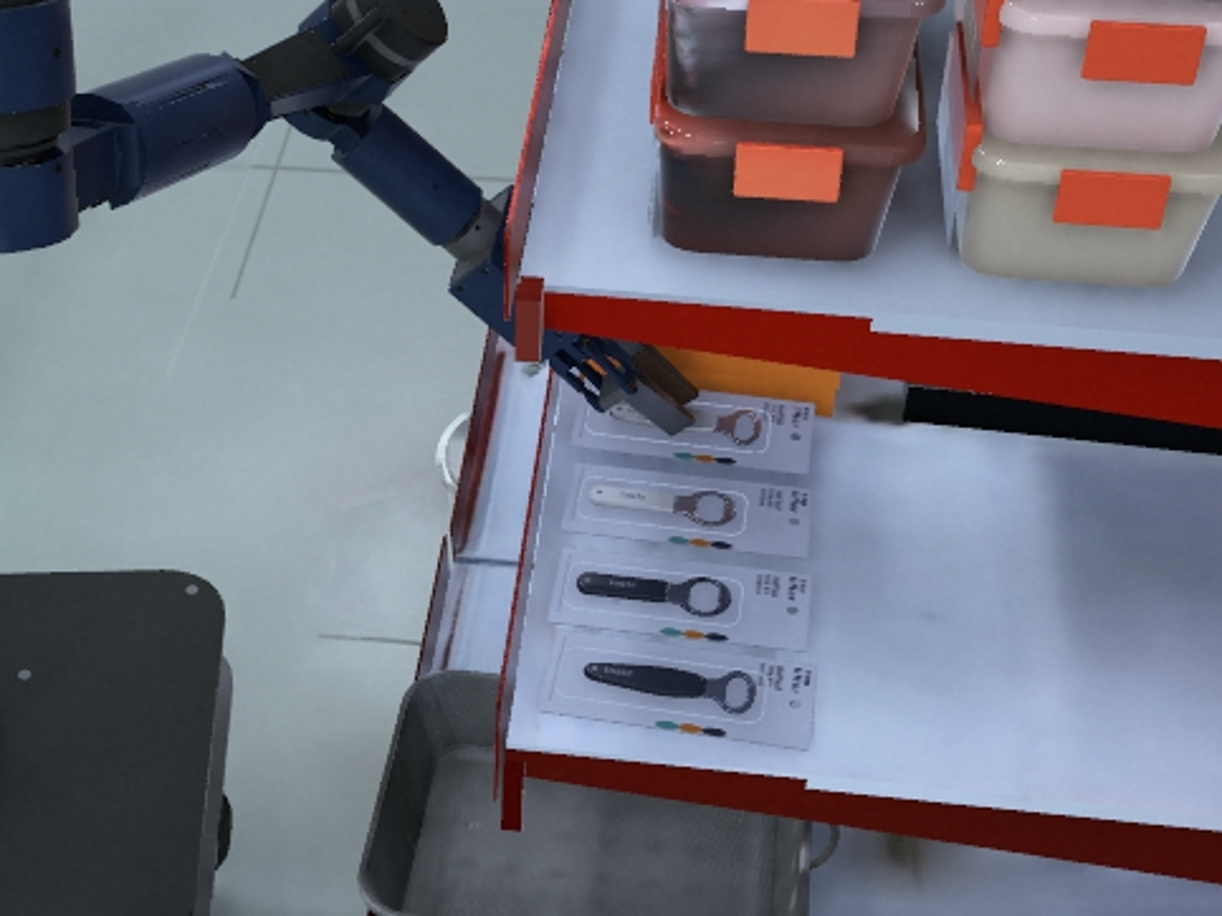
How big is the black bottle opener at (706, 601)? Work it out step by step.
Physical size ≈ 16.1 cm
Edges: (554, 585), (809, 613)
Size in pixels = √((809 − 554)² + (613 − 585)²) = 257 px
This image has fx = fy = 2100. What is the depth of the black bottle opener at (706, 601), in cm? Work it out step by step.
Depth = focal length × physical size ÷ size in pixels = 2100 × 16.1 ÷ 257 = 131.6 cm
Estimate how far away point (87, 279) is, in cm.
323.6
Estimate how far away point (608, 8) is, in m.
1.26
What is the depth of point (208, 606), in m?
2.11
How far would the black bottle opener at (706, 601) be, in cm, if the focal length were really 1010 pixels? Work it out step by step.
Depth = focal length × physical size ÷ size in pixels = 1010 × 16.1 ÷ 257 = 63.3 cm
